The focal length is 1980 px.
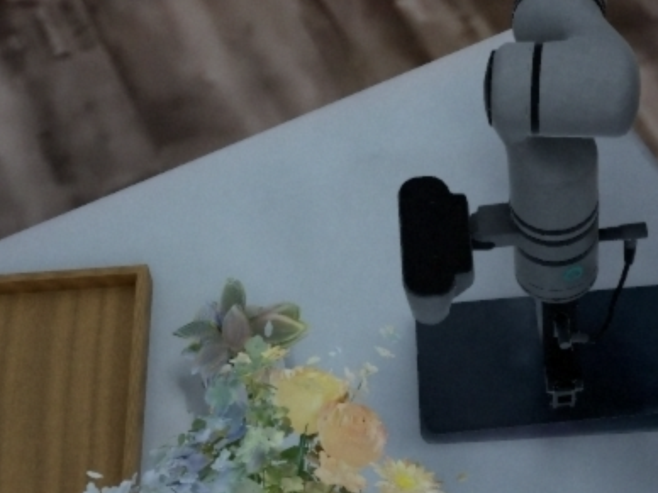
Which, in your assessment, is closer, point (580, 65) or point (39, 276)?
point (580, 65)

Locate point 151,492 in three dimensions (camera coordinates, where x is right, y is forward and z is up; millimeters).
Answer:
(-97, 1087, -135)

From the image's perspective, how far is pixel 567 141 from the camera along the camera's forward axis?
1235 mm

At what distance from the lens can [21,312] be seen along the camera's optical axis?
1.591 metres

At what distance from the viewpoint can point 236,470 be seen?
1.098 meters

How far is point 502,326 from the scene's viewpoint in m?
1.514

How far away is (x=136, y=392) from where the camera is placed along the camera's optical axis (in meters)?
1.511

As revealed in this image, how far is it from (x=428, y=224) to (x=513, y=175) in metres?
0.077

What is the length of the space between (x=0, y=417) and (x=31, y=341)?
0.072 meters

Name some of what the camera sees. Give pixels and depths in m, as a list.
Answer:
- wooden tray (144,288): 1.570 m

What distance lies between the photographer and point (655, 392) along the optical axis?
4.846ft

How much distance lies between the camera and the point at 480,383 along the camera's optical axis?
1489 millimetres

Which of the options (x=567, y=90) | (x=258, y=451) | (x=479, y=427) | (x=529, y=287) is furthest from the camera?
(x=479, y=427)

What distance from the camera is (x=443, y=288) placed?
126.3 centimetres

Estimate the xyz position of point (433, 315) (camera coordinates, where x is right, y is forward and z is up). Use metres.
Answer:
(0.067, 1.283, -0.045)

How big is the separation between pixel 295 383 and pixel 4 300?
517 mm

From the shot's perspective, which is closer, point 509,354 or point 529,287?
point 529,287

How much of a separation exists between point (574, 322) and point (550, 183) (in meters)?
0.164
